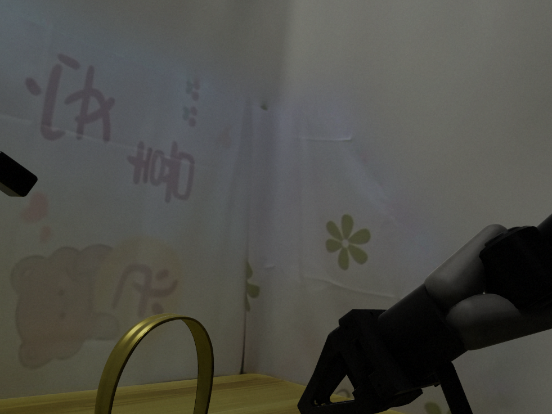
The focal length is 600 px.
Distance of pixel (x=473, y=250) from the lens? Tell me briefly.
Estimated at 42.9 centimeters.
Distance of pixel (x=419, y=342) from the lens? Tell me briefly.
Estimated at 41.1 centimeters.
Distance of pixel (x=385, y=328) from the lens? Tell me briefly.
Estimated at 42.9 centimeters.
